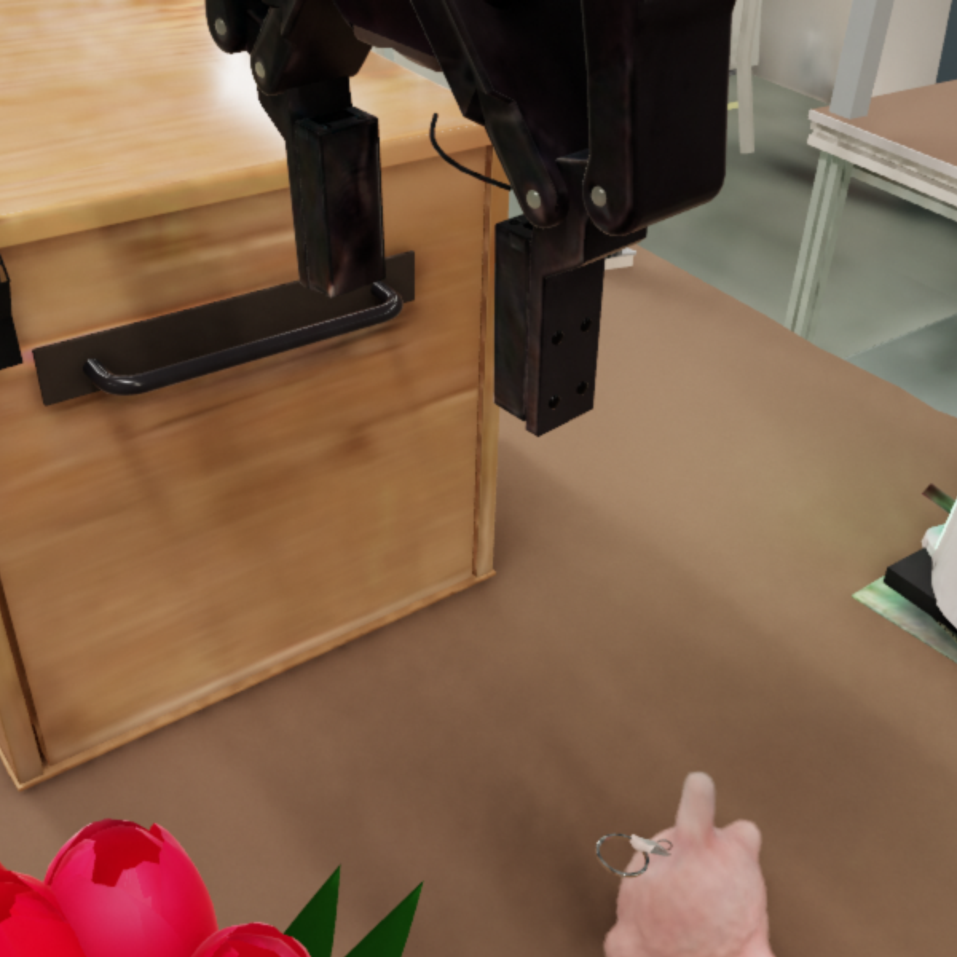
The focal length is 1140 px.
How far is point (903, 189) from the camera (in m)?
1.759
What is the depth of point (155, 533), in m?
0.624
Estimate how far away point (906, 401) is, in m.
1.070
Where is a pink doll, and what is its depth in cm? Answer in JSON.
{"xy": [720, 929], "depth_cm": 53.4}
